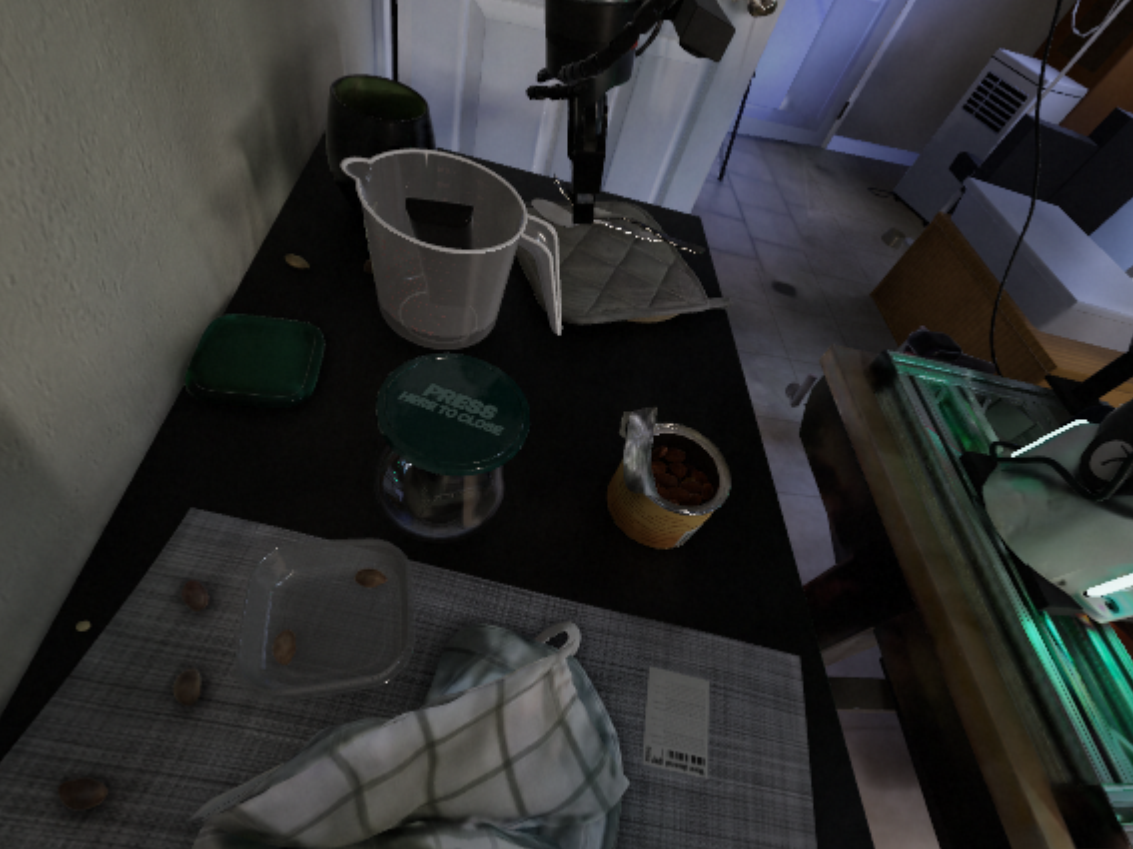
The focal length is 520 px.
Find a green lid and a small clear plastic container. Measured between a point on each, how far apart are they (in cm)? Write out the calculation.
Green lid: at (446, 394), depth: about 31.0 cm
Small clear plastic container: at (374, 640), depth: about 32.7 cm
Difference in the image plane: about 15.9 cm
Depth difference = 32.7 - 31.0 = 1.7 cm
Distance = sqrt(difference in the image plane^2 + depth difference^2) = sqrt(15.9^2 + 1.7^2) = 16.0 cm
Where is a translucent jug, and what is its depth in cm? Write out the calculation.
Pixel: (468, 280)
Edge pixels: (441, 151), (468, 345)
Apparent size = sqrt((468 - 441)^2 + (345 - 151)^2) = 196 px
True size: about 16.2 cm
Distance = focal length * true size / apparent size = 520 * 16.2 / 196 = 43.0 cm
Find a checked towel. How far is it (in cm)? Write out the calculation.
Pixel: (516, 848)
Edge pixels: (247, 782), (629, 782)
Apparent size = 629 - 247 = 382 px
True size: about 19.6 cm
Distance = focal length * true size / apparent size = 520 * 19.6 / 382 = 26.7 cm
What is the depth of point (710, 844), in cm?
31.9
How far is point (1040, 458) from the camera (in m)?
0.480
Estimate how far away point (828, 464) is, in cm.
70.8
